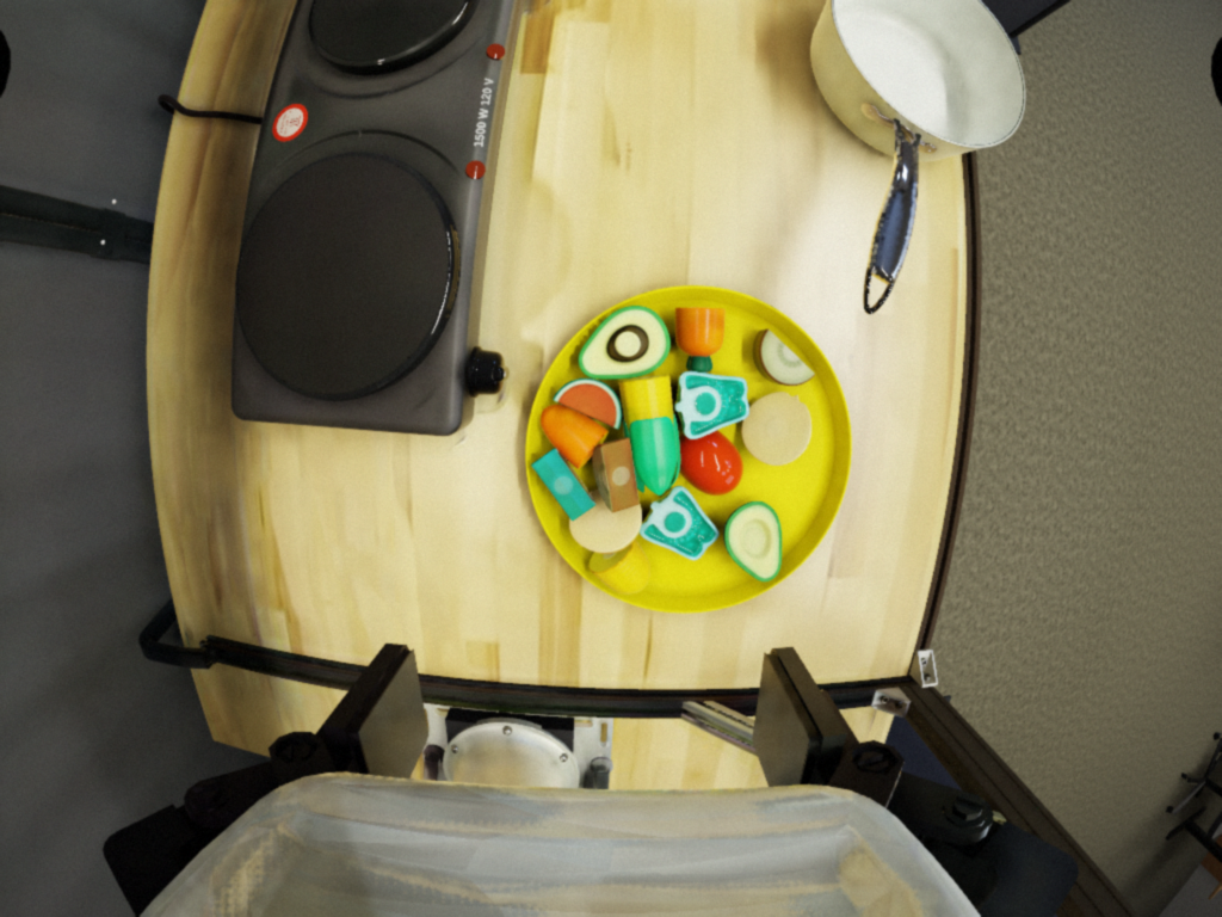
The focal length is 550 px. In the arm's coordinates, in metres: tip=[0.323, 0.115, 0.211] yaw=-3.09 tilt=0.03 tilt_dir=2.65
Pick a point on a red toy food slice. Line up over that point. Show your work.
Red toy food slice: at (587, 402)
Spot straight below the gripper: (594, 472)
Gap right in the image: about -0.004 m
Gap up in the image: about 0.054 m
Image right, in the arm's axes = (cos(yaw), sin(yaw)) = (cos(-3.09), sin(-3.09)) = (-0.999, -0.052)
Image up, in the arm's axes = (-sin(yaw), cos(yaw)) = (0.052, -0.999)
Move = gap right * image right + gap up * image up = -0.004 * (-0.999, -0.052) + 0.054 * (0.052, -0.999) = (0.007, -0.054) m
New position = tip + move = (0.323, 0.115) + (0.007, -0.054) = (0.330, 0.061) m
Length of the move = sqrt(0.007^2 + (-0.054)^2) = 0.054 m
Lined up before the move (within 0.02 m)? 0.054 >= 0.02, so no
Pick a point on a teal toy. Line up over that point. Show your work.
Teal toy: at (676, 514)
Spot straight below the gripper: (594, 472)
Gap right in the image: about 0.061 m
Gap up in the image: about -0.028 m
Image right, in the arm's axes = (cos(yaw), sin(yaw)) = (cos(-3.09), sin(-3.09)) = (-0.999, -0.052)
Image up, in the arm's axes = (-sin(yaw), cos(yaw)) = (0.052, -0.999)
Move = gap right * image right + gap up * image up = 0.061 * (-0.999, -0.052) + (-0.028) * (0.052, -0.999) = (-0.062, 0.025) m
New position = tip + move = (0.323, 0.115) + (-0.062, 0.025) = (0.261, 0.140) m
Length of the move = sqrt((-0.062)^2 + 0.025^2) = 0.067 m
Lined up before the move (within 0.02 m)? 0.067 >= 0.02, so no
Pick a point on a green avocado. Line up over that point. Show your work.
Green avocado: at (640, 342)
Spot straight below the gripper: (594, 472)
Gap right in the image: about 0.032 m
Gap up in the image: about 0.097 m
Image right, in the arm's axes = (cos(yaw), sin(yaw)) = (cos(-3.09), sin(-3.09)) = (-0.999, -0.052)
Image up, in the arm's axes = (-sin(yaw), cos(yaw)) = (0.052, -0.999)
Move = gap right * image right + gap up * image up = 0.032 * (-0.999, -0.052) + 0.097 * (0.052, -0.999) = (-0.027, -0.099) m
New position = tip + move = (0.323, 0.115) + (-0.027, -0.099) = (0.296, 0.016) m
Length of the move = sqrt((-0.027)^2 + (-0.099)^2) = 0.103 m
Lined up before the move (within 0.02 m)? 0.103 >= 0.02, so no
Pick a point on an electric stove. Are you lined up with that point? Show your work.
Electric stove: at (371, 297)
Spot straight below the gripper: (594, 472)
Gap right in the image: about -0.142 m
Gap up in the image: about 0.131 m
Image right, in the arm's axes = (cos(yaw), sin(yaw)) = (cos(-3.09), sin(-3.09)) = (-0.999, -0.052)
Image up, in the arm's axes = (-sin(yaw), cos(yaw)) = (0.052, -0.999)
Move = gap right * image right + gap up * image up = -0.142 * (-0.999, -0.052) + 0.131 * (0.052, -0.999) = (0.149, -0.123) m
New position = tip + move = (0.323, 0.115) + (0.149, -0.123) = (0.472, -0.008) m
Length of the move = sqrt(0.149^2 + (-0.123)^2) = 0.193 m
Lined up (within 0.02 m)? 0.193 >= 0.02, so no
